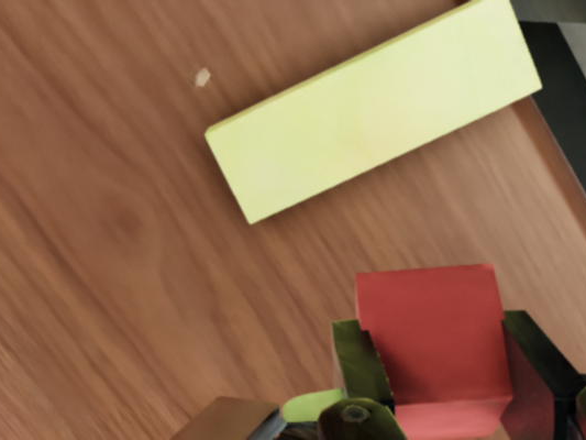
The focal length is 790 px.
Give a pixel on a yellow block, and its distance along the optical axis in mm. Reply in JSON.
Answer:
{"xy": [459, 86], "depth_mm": 217}

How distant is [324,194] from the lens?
23.9 cm

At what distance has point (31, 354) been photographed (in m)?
0.250

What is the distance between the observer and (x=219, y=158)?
221 millimetres

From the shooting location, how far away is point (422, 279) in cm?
16.3

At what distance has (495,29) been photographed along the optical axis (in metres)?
0.214

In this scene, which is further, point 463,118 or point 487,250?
point 487,250

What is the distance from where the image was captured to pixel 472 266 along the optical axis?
16.4 centimetres

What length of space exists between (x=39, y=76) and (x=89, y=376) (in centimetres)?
9.5

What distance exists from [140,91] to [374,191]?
0.075 metres

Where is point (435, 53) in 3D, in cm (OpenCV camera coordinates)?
(3.9, -4.5, 21.5)

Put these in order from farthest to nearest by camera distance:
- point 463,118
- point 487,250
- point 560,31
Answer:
point 560,31
point 487,250
point 463,118

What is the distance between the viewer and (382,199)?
24.0cm

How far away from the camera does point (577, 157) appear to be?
3.185 ft

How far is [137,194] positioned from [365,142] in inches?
2.77

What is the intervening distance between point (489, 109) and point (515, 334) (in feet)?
0.284

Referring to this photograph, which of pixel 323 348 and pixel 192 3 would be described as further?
pixel 323 348

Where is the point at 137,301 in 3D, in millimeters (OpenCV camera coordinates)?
(-48, 26, 247)
